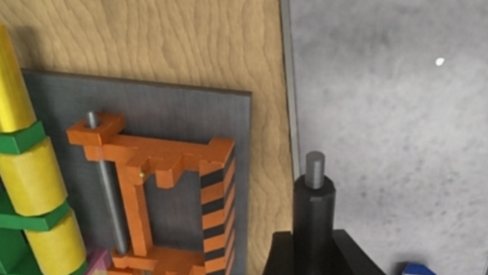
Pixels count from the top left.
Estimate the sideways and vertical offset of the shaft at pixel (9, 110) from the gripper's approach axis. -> Left: 13.2 centimetres and up: 4.9 centimetres
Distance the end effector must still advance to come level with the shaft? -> Around 3.1 centimetres
